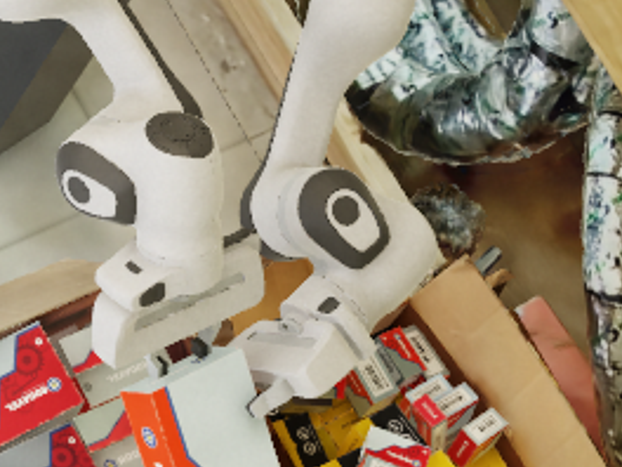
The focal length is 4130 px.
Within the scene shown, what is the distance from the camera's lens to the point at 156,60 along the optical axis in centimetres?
425.4

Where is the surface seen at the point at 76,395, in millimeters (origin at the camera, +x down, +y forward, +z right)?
(173, 4426, -251)

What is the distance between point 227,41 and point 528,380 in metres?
1.403

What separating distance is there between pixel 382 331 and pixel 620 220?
53.8cm

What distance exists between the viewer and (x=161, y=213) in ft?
13.631

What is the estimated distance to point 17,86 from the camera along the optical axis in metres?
5.422

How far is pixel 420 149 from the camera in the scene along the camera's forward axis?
18.484ft

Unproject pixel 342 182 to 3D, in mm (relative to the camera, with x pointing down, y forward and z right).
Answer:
(-53, 4353, 33)

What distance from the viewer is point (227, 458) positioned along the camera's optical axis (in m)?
4.306

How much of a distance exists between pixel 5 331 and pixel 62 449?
5.52 inches

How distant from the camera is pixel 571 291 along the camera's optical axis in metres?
5.870

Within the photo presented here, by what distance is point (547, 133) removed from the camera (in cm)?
553.8

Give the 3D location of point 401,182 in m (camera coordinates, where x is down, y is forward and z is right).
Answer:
(-0.072, 5.854, 0.128)

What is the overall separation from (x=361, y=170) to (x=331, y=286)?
1141 mm

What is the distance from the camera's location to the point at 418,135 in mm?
5624

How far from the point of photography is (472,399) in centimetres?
460.6
